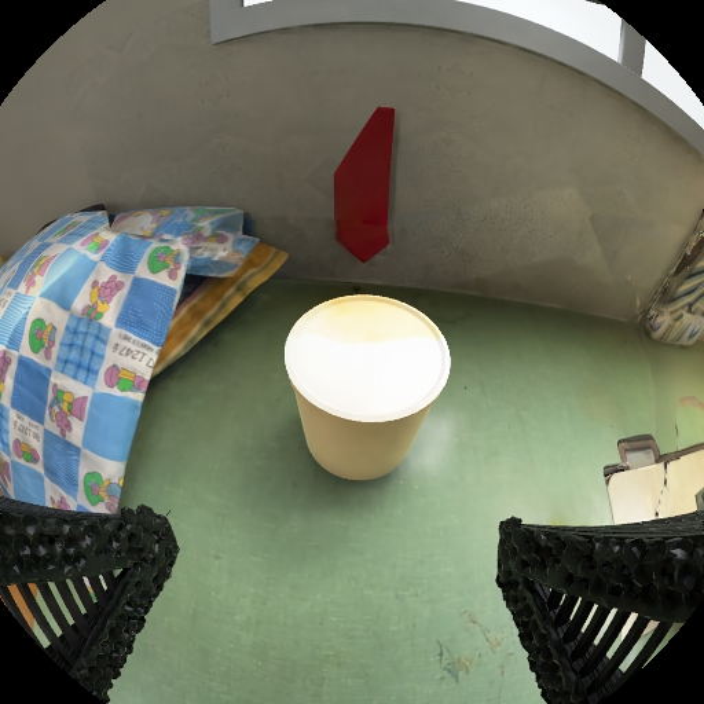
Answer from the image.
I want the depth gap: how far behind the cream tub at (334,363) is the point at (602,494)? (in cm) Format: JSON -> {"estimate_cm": 2.9}
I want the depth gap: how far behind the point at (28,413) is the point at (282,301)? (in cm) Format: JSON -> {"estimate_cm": 20.2}
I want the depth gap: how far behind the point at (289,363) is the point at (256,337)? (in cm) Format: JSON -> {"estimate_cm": 14.1}
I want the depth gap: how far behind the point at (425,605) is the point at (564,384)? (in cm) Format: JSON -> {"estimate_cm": 11.7}
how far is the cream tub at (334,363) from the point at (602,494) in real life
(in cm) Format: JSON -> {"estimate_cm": 26.0}
